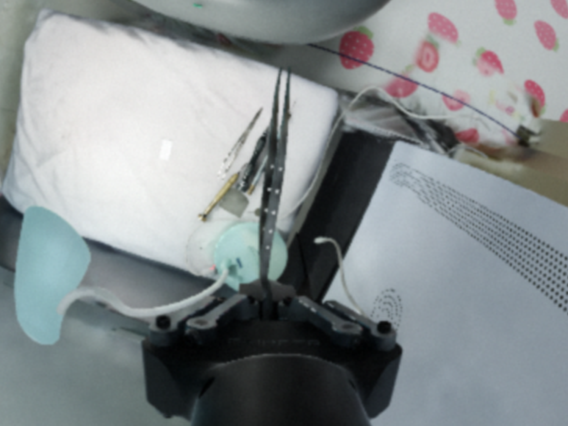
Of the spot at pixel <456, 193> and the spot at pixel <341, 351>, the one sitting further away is the spot at pixel <456, 193>.
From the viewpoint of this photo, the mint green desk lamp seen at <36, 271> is 27 centimeters away.
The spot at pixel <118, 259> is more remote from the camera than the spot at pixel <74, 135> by 14 centimeters.
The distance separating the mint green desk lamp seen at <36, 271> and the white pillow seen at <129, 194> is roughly 29 centimeters.
